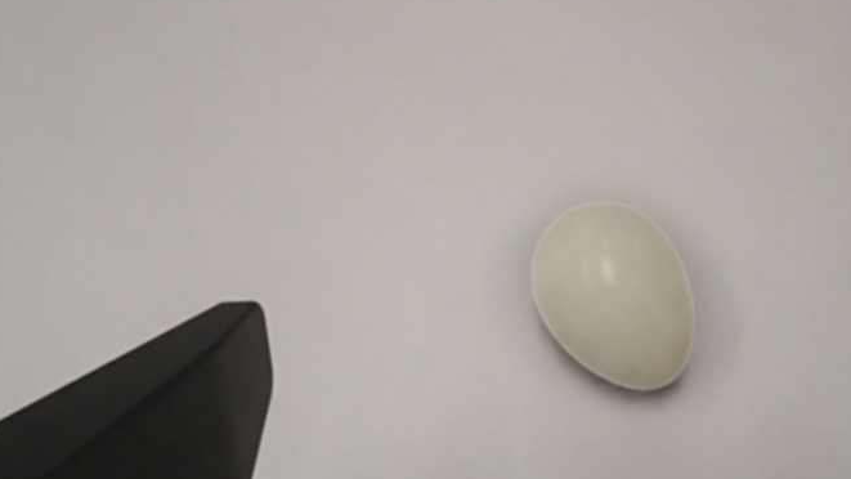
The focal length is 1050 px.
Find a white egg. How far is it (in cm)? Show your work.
Position in the image: (613, 295)
Endpoints: (571, 208), (660, 387)
Size in the image = sqrt((660 - 571)^2 + (387 - 208)^2) = 200 px
True size: about 6.1 cm
Depth = focal length * true size / size in the image = 1050 * 6.1 / 200 = 32.0 cm
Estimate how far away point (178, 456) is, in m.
0.086
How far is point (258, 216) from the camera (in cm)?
36.6
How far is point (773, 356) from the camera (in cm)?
35.4
